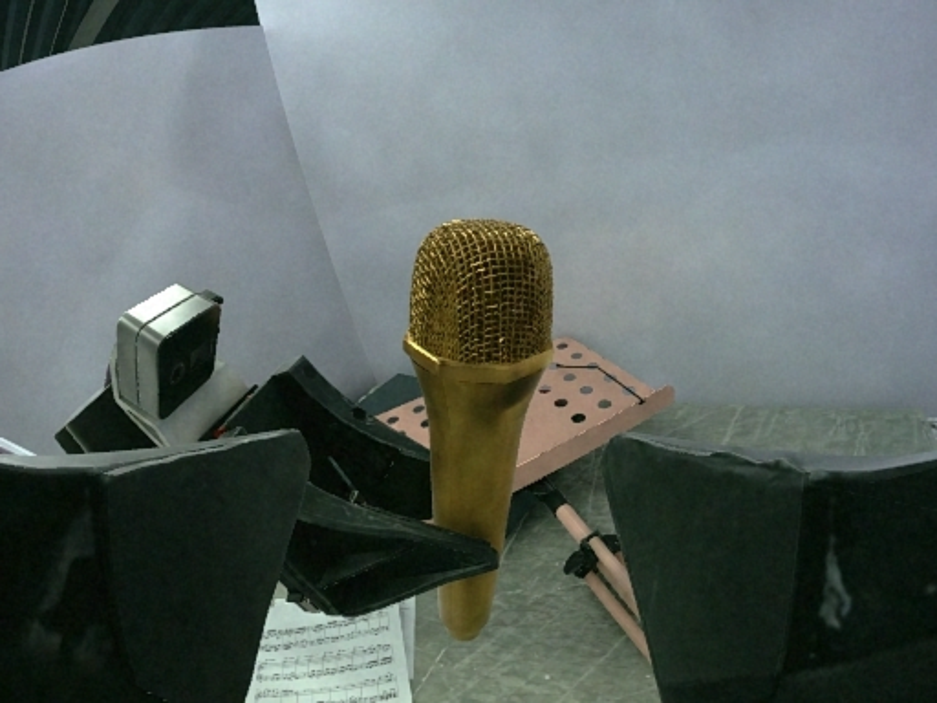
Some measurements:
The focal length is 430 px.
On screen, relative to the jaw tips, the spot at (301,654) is lower.
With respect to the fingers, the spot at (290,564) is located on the left.
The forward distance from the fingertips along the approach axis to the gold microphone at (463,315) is 1.4 in.
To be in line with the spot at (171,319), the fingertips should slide 4.1 in to the left.
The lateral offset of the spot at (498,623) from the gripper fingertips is 1.5 in to the right.
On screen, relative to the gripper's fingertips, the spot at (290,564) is lower.
